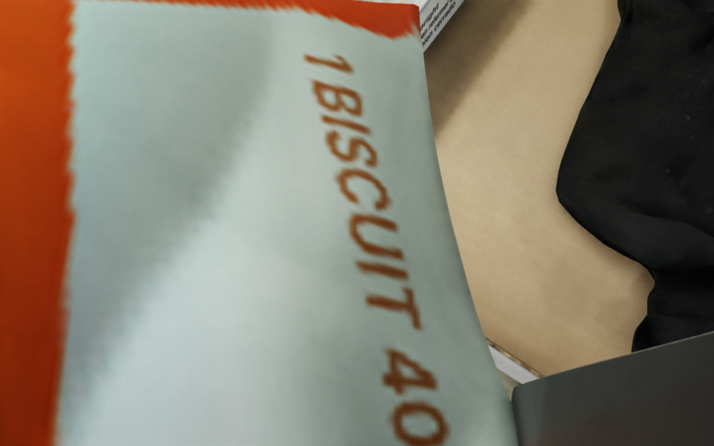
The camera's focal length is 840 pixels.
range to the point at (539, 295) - 31.8 cm
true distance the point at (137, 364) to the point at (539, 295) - 25.8 cm
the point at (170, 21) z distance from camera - 9.7 cm
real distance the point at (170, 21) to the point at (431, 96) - 25.6 cm
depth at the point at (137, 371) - 7.6 cm
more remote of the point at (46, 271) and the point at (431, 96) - the point at (431, 96)
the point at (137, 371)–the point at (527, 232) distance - 26.5 cm
